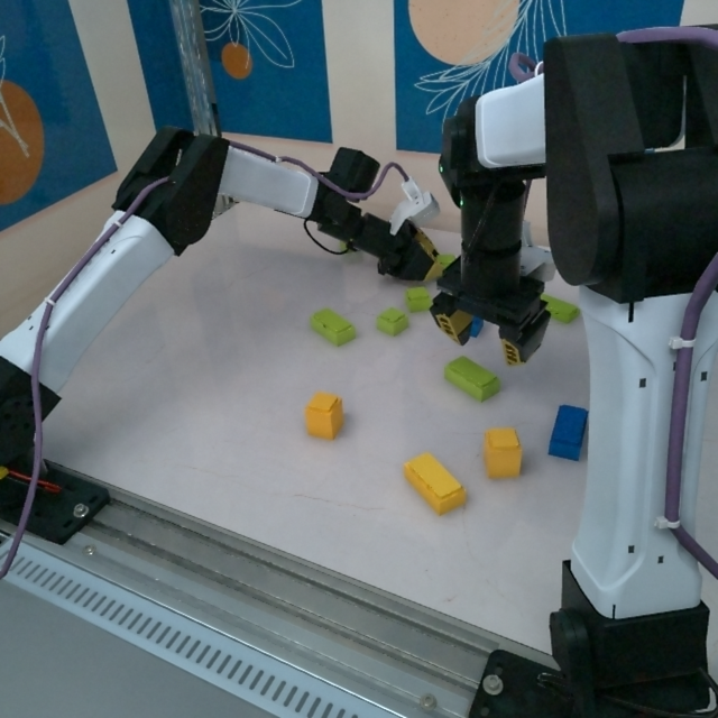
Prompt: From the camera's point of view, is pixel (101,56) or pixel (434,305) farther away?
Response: pixel (101,56)

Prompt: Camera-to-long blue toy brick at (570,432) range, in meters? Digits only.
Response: 0.707

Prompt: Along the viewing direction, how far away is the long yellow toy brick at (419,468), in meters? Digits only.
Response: 0.677

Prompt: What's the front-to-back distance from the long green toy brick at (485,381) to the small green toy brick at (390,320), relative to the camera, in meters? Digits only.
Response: 0.121

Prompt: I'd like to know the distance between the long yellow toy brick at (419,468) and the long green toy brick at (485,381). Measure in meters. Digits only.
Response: 0.162

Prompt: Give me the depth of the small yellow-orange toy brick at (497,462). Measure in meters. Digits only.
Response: 0.679

